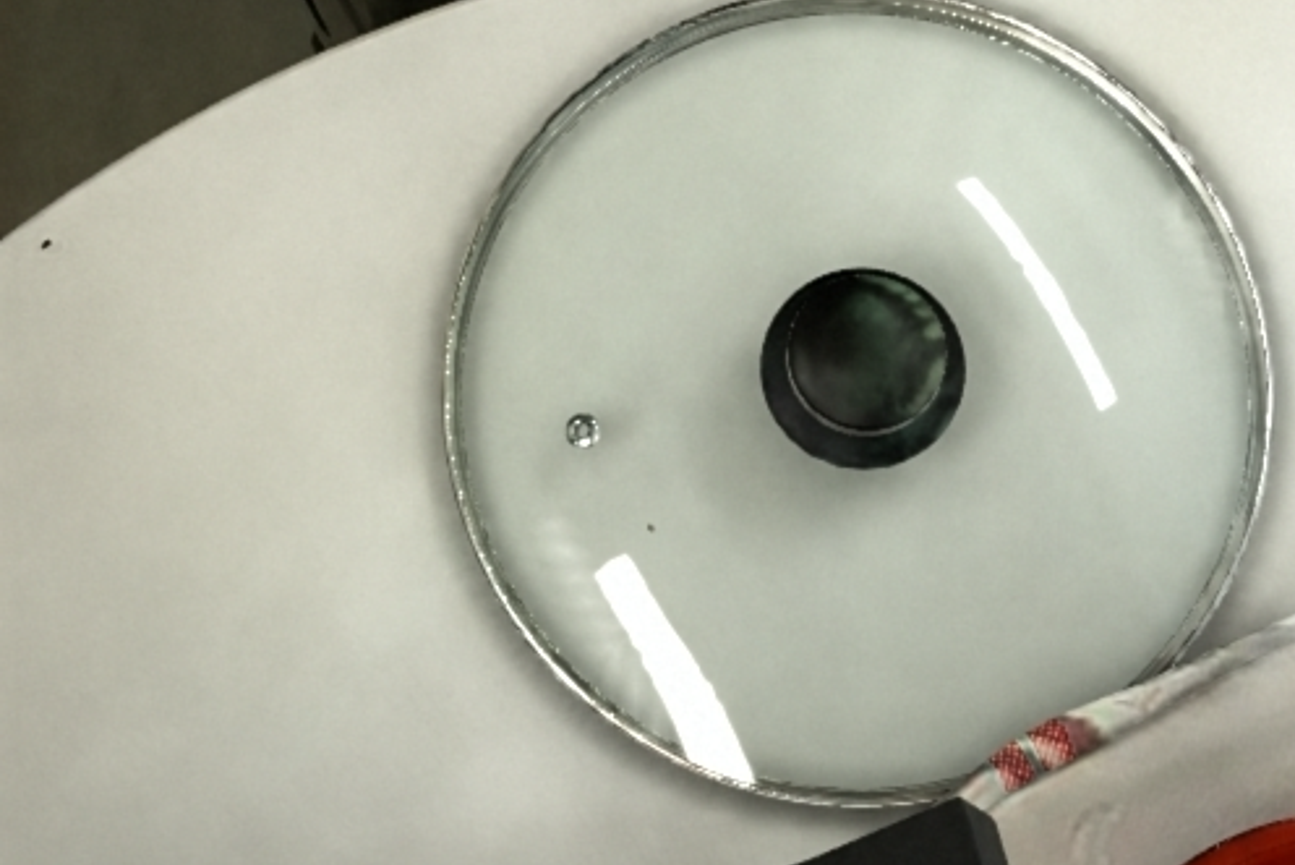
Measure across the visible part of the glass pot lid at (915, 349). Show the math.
True size ≈ 24.5 cm
Endpoints: (491, 587), (1210, 185)
Apparent size = √((1210 − 491)² + (587 − 185)²) = 824 px
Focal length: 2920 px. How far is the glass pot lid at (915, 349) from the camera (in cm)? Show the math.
Distance = focal length × true size / apparent size = 2920 × 24.5 / 824 = 86.8 cm
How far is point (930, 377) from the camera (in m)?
0.819
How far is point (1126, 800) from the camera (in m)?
0.829
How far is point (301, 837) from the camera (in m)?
0.841
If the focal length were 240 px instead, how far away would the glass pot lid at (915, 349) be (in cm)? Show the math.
Distance = focal length × true size / apparent size = 240 × 24.5 / 824 = 7.1 cm
